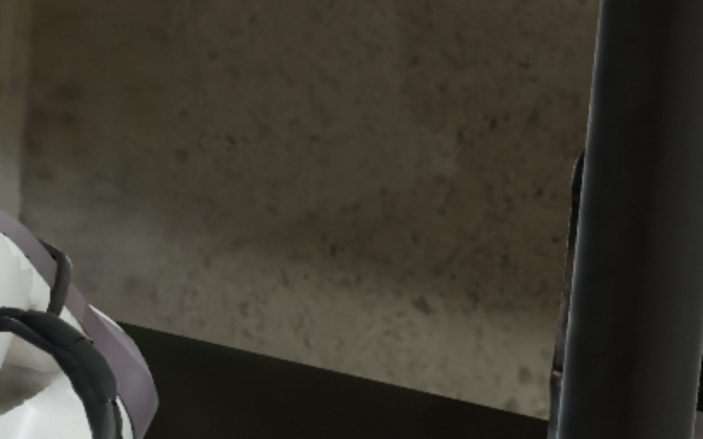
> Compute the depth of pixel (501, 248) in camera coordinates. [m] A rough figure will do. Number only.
2.5
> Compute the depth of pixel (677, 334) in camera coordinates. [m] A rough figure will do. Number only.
1.0
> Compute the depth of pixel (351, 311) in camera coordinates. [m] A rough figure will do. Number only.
2.5
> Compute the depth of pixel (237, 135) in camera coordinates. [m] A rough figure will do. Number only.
2.5
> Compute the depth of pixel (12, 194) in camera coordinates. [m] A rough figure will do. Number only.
2.6
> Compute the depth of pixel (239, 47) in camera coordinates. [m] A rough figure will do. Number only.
2.5
